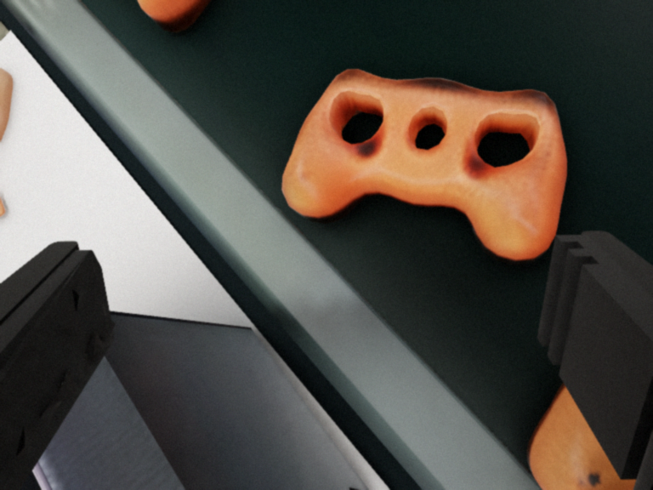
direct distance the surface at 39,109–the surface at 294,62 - 19 cm
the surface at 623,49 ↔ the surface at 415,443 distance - 23 cm
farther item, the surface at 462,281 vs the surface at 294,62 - the surface at 294,62
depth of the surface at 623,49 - 28 cm
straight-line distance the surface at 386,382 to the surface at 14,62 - 35 cm
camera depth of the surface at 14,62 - 39 cm
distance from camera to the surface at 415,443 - 26 cm
